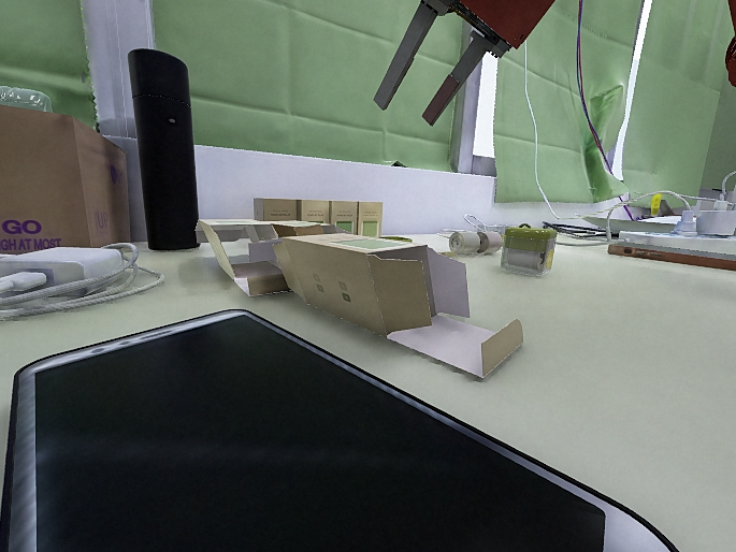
Taking depth into account, the clear jar at (527, 261) and the plugged charger at (705, 218) are 42.7 cm apart.
Taking depth into account, the coiled charger cable at (58, 289) and the point at (540, 317) are 29.3 cm apart.
The open cream box at (269, 272) sits 27.3 cm from the camera.
